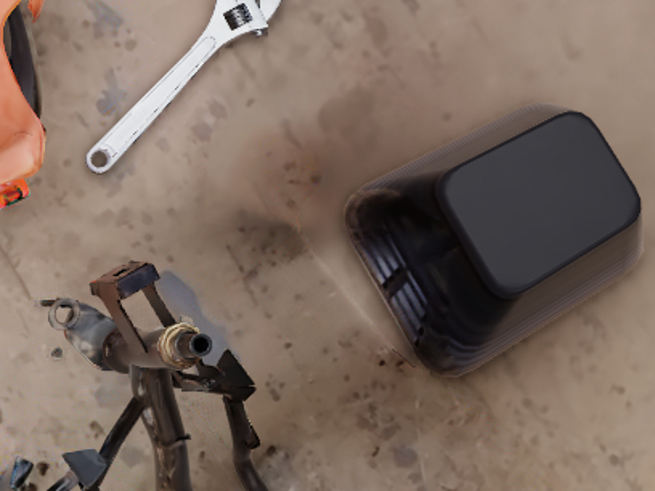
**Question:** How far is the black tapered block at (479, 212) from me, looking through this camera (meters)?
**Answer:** 2.46 m.

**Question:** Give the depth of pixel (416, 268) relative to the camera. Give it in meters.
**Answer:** 2.56 m.

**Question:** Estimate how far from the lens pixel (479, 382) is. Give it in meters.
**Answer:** 2.64 m.

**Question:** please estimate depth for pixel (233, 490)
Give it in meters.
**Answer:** 2.58 m.

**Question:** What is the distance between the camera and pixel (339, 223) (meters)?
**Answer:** 2.67 m.

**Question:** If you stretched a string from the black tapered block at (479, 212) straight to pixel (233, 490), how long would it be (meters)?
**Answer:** 0.48 m.

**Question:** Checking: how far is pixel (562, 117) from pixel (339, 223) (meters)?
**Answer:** 0.35 m.

